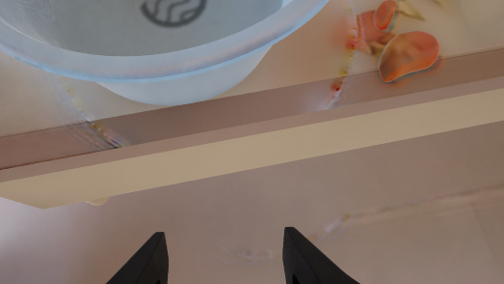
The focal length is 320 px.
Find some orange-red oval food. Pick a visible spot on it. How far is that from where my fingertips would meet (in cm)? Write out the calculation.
Where the fingertips would meet: pixel (225, 243), depth: about 10.9 cm
Orange-red oval food: pixel (408, 59), depth: about 29.2 cm
Forward = object depth - fingertip depth = 29.2 - 10.9 = 18.3 cm
Right of the fingertips: about 16.4 cm
Down from the fingertips: about -12.0 cm
Straight-line distance = sqrt(forward^2 + right^2 + down^2) = sqrt(18.3^2 + 16.4^2 + (-12.0)^2) = 27.3 cm
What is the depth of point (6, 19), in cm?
20.5
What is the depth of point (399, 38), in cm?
30.2
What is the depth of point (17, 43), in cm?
18.5
